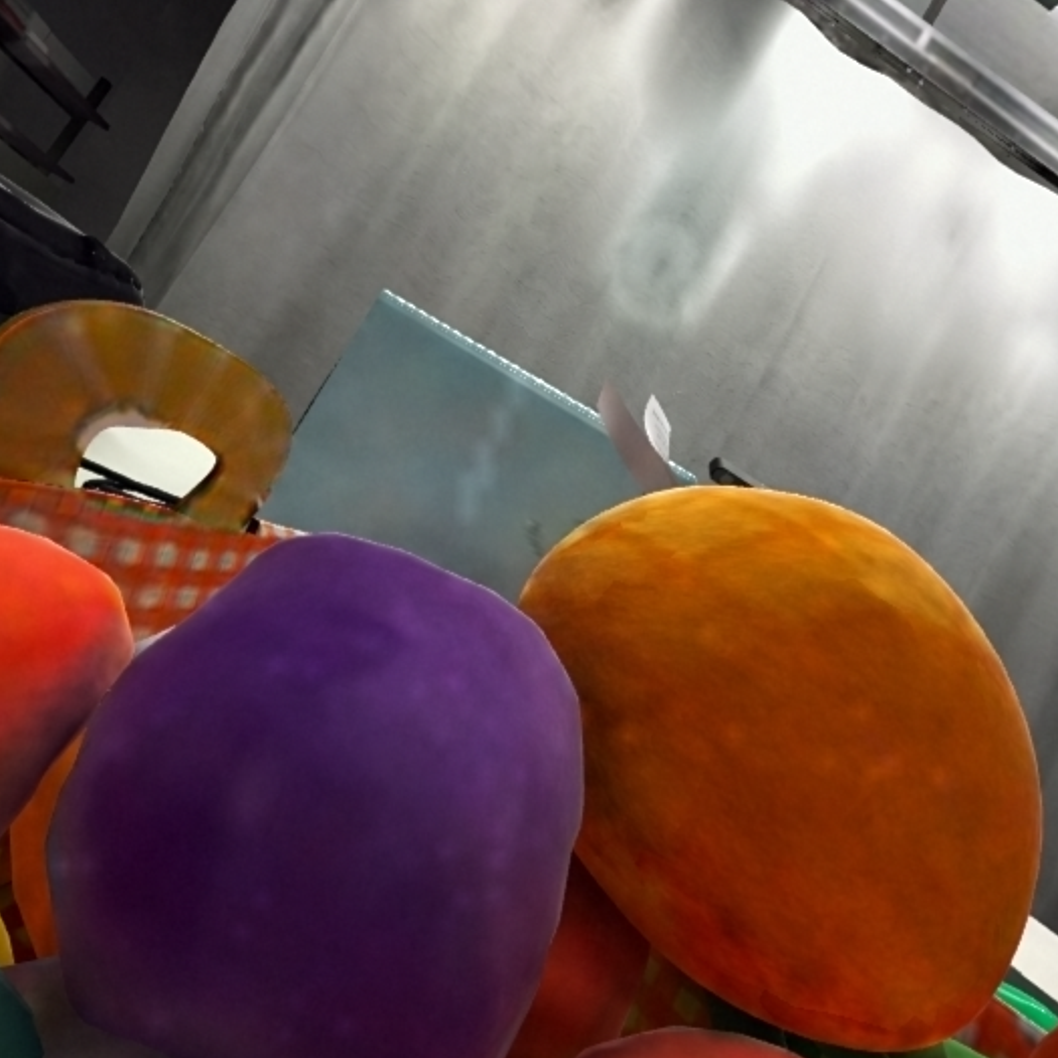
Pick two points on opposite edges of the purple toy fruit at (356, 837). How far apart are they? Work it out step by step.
Real span ≈ 5.3 cm
Endpoints: (89, 724), (557, 923)
Apparent span = √((557 − 89)² + (923 − 724)²) = 509 px
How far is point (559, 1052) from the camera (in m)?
0.09
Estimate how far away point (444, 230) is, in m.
1.23
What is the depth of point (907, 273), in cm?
132.5
